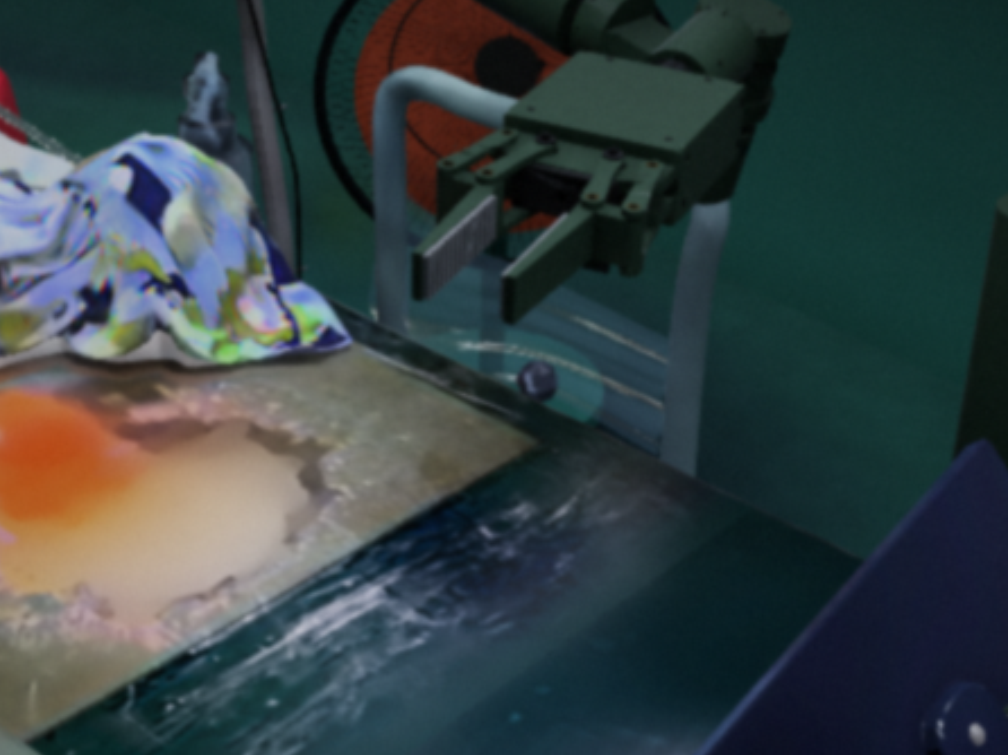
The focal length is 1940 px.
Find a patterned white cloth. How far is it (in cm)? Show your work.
Location: (73, 270)
Edges: (133, 135), (147, 359)
Size in pixels = √((147 − 133)² + (359 − 135)²) = 224 px
Physical size ≈ 13.1 cm
Distance from the camera = focal length × physical size / size in pixels = 1940 × 13.1 / 224 = 113.5 cm
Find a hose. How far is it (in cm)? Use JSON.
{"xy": [256, 82], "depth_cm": 143.9}
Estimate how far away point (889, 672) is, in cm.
58.8
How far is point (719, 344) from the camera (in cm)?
255.5
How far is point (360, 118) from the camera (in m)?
2.079
